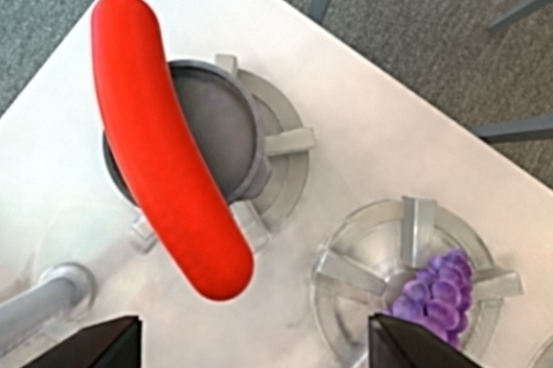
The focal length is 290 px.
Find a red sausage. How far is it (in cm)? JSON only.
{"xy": [149, 120], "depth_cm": 8.7}
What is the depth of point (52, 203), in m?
0.207
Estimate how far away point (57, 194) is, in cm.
20.8
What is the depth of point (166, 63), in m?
0.100
